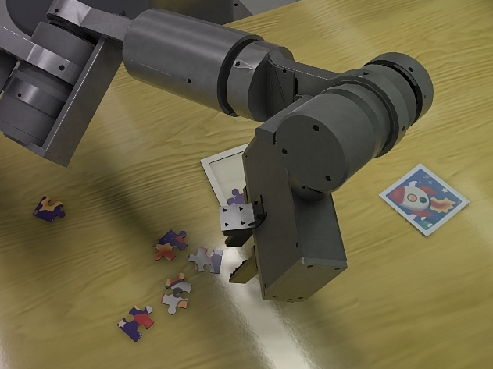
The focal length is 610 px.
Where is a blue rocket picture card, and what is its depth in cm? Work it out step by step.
Location: (427, 212)
Edges: (400, 178), (448, 219)
Apparent span = √((448 − 400)² + (219 − 178)²) = 63 px
Real span ≈ 7.5 cm
Depth = focal length × real span ÷ apparent span = 610 × 7.5 ÷ 63 = 72.6 cm
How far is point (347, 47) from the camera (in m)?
0.91
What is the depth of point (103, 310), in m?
0.71
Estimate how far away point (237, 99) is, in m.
0.47
